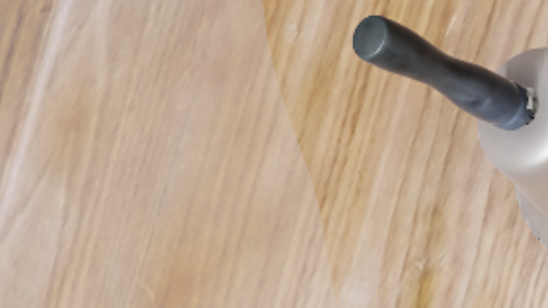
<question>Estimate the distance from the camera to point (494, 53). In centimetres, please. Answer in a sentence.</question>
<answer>The depth is 104.4cm.</answer>
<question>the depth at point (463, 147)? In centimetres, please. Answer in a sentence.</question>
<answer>Its depth is about 104.2cm.</answer>
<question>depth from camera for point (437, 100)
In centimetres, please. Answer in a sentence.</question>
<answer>The depth is 105.5cm.</answer>
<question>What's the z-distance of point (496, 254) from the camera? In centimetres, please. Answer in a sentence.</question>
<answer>Point (496, 254) sits about 102.1cm away.</answer>
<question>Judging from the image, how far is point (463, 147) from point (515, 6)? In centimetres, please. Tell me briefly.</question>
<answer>Just about 5.0cm.</answer>
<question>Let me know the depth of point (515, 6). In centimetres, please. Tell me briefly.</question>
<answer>Looks like 104.4cm.</answer>
